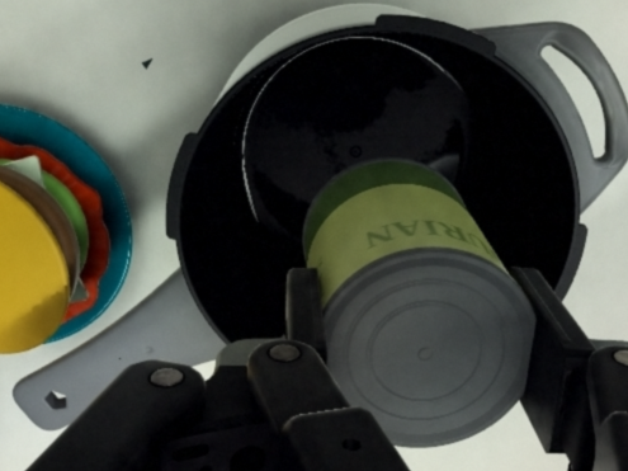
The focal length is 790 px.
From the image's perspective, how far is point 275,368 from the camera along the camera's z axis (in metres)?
0.122

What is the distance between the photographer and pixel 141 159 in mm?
303

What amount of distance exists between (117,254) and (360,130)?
0.346 ft

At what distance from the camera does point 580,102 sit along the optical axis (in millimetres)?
303

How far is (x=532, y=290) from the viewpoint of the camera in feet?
0.520

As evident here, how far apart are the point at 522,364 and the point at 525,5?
0.175 m

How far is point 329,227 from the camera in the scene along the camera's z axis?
0.589 feet

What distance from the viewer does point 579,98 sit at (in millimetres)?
303

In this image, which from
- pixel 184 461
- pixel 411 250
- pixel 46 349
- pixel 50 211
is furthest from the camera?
pixel 46 349

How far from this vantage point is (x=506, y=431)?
0.355 m

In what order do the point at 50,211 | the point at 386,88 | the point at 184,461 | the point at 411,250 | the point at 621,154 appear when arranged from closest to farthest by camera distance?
the point at 184,461
the point at 411,250
the point at 621,154
the point at 50,211
the point at 386,88

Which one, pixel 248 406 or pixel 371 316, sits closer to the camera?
pixel 248 406

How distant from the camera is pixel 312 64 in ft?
0.944

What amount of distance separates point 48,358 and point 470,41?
0.223m

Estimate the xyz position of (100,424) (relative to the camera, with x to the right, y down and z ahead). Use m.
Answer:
(-0.030, 0.026, 0.108)

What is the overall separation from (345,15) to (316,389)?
145 mm

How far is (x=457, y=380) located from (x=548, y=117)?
89 millimetres

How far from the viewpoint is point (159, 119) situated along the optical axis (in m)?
0.298

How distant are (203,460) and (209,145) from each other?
0.493 feet

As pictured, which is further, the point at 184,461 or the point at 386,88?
the point at 386,88

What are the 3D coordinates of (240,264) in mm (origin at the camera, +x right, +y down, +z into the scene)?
(-26, 10, 278)

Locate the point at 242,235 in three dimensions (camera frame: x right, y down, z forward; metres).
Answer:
(-0.027, 0.000, 0.295)

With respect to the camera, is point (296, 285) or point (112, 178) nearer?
point (296, 285)
